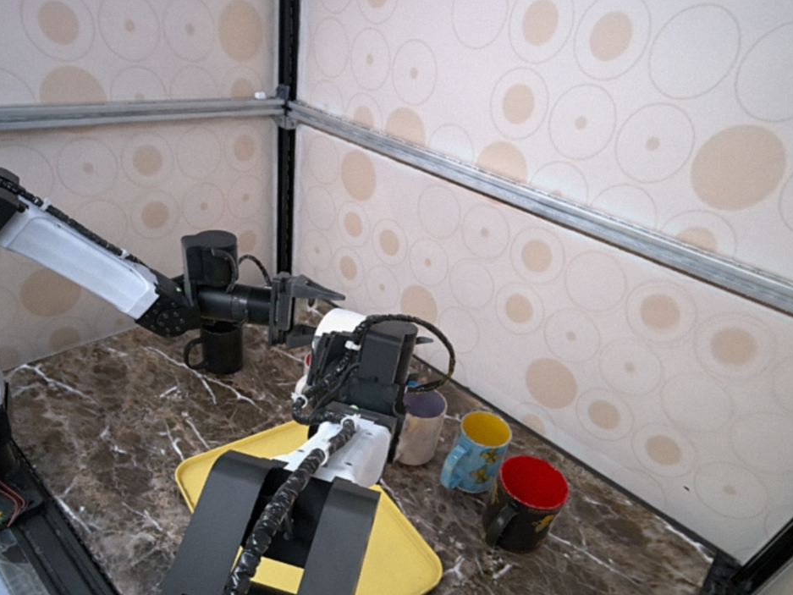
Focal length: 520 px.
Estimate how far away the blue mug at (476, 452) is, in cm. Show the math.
Actual span ≈ 13.7 cm
Edge pixels: (462, 489), (492, 413)
Apparent span = √((492 − 462)² + (489 − 413)²) = 82 px
Distance = focal length × actual span / apparent span = 520 × 13.7 / 82 = 86.9 cm
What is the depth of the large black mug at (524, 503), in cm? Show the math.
Actual span ≈ 15.0 cm
Edge pixels: (505, 550), (543, 460)
Apparent span = √((543 − 505)² + (550 − 460)²) = 98 px
Distance = focal length × actual span / apparent span = 520 × 15.0 / 98 = 79.6 cm
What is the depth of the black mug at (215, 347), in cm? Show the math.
Actual span ≈ 10.9 cm
Edge pixels: (184, 347), (243, 347)
Apparent span = 243 − 184 = 59 px
Distance = focal length × actual span / apparent span = 520 × 10.9 / 59 = 96.1 cm
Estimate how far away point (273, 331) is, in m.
0.75
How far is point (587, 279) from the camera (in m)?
0.88
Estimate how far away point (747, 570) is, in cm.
83.7
